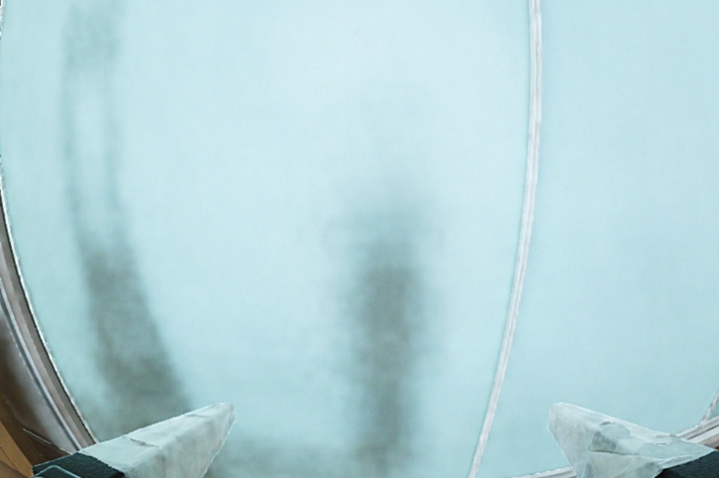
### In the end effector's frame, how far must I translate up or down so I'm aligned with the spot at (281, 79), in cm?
23.3 centimetres up

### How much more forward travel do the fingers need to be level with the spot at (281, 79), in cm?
21.0 centimetres

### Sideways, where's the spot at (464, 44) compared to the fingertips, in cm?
7.9 centimetres to the right

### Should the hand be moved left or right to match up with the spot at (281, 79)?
left

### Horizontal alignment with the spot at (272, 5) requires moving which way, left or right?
left

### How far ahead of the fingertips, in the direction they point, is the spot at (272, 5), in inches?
7.1 inches

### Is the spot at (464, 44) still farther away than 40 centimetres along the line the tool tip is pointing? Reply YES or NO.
NO

